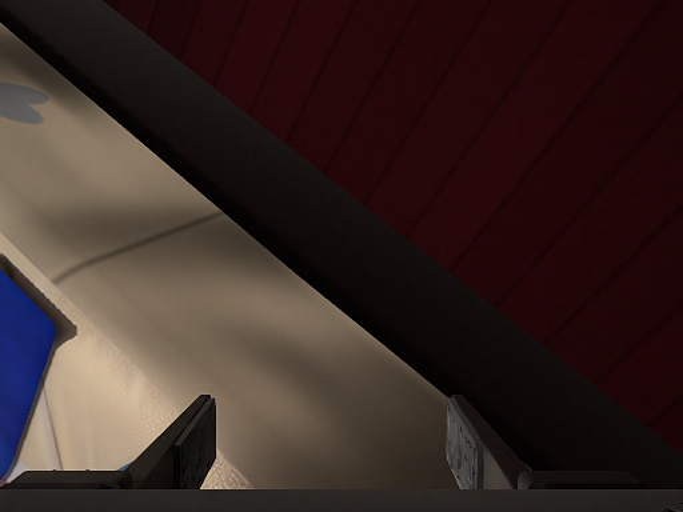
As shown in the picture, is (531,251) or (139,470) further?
(531,251)

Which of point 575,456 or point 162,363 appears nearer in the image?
point 162,363

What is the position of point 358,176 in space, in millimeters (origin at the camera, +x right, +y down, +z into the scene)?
(27, -131, 864)

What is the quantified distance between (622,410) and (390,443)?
47.5 centimetres

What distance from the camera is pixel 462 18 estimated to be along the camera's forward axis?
0.72 meters

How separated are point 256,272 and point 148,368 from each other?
17.5 centimetres

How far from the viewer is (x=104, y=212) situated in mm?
512

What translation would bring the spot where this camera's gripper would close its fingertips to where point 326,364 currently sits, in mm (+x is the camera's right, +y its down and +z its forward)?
(-11, 38, 299)

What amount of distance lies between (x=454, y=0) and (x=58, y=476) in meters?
0.76

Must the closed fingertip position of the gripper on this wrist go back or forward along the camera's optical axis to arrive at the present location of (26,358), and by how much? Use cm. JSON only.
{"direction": "forward", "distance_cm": 23.0}

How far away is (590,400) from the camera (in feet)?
2.41

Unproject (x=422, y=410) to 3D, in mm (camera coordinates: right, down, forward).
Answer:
(79, 151, 516)

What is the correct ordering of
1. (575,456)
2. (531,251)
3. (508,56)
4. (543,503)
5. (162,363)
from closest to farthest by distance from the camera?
(543,503), (162,363), (575,456), (508,56), (531,251)

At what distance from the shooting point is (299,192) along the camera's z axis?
794 mm

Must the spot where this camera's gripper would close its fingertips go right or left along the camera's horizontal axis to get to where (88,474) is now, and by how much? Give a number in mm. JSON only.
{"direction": "left", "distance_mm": 56}

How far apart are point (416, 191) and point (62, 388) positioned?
1.858 feet

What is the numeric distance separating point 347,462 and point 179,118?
1.908 feet

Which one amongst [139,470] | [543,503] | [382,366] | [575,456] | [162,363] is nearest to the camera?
[543,503]

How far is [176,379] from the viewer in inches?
16.08

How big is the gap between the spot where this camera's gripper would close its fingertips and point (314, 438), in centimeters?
24.0

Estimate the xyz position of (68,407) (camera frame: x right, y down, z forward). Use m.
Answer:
(-0.223, 0.124, 0.430)

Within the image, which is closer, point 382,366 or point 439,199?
point 382,366

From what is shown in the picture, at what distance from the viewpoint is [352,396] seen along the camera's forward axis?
483 mm

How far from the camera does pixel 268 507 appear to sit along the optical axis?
103 mm

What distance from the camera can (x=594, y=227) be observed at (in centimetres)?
71.9

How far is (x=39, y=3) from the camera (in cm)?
86.5

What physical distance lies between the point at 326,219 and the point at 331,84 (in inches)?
9.16
